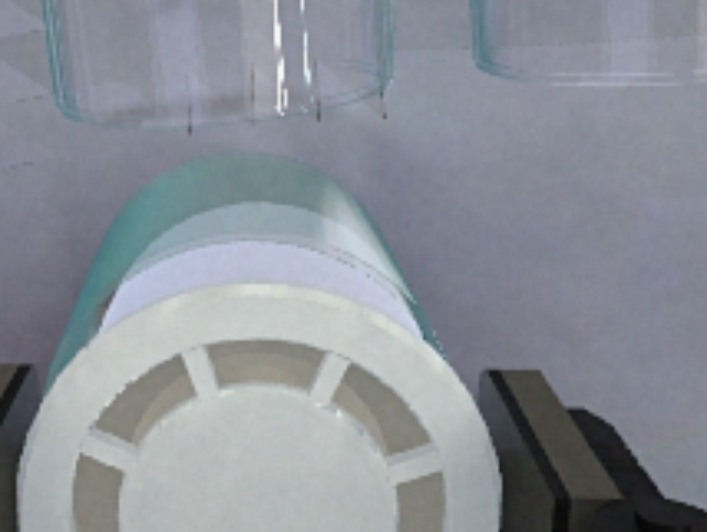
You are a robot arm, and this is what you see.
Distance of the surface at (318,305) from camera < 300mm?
yes
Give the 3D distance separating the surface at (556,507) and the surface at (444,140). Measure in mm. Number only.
98
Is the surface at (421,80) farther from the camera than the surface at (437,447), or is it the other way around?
surface at (421,80)
